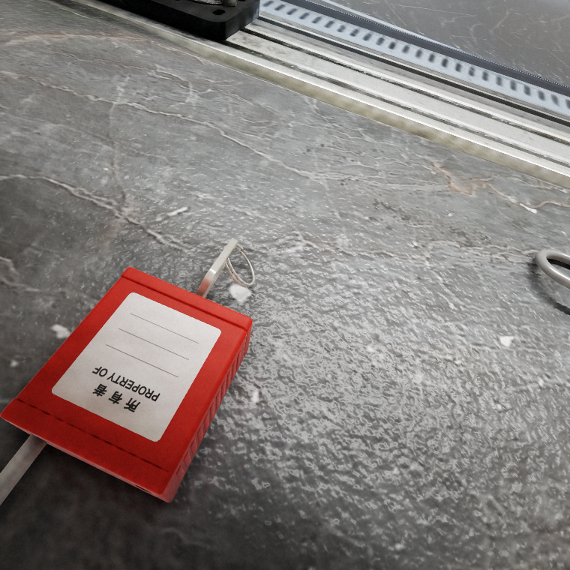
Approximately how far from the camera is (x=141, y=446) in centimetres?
7.7

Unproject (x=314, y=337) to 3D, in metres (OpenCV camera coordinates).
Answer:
(0.010, 0.018, 0.123)

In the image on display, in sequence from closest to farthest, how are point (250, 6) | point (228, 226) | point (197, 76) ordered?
point (228, 226) → point (197, 76) → point (250, 6)

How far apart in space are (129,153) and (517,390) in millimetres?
180

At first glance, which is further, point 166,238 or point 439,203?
point 439,203

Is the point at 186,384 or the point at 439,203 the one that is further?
the point at 439,203

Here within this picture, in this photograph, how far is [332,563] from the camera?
0.087m

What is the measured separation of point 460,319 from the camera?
0.137m

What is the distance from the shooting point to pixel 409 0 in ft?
1.184

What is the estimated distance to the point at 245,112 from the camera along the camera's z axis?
0.200 metres

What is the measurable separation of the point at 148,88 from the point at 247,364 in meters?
0.169

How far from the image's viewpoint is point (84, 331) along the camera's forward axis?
8.9 centimetres

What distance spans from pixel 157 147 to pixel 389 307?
4.95 inches

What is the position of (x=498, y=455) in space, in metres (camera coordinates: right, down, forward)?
(0.063, 0.051, 0.109)

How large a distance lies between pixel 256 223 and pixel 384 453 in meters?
0.095

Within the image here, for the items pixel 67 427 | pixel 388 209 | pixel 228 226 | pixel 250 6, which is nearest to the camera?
pixel 67 427

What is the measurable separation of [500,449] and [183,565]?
0.093 metres

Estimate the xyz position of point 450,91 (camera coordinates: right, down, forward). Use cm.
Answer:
(11.7, -13.8, 26.0)

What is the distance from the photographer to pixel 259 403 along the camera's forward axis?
10.7 centimetres

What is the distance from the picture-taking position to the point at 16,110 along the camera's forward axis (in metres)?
0.169

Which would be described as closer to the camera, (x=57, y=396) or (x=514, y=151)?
(x=57, y=396)

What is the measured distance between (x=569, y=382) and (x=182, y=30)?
29.2 cm

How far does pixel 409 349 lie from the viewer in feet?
0.413
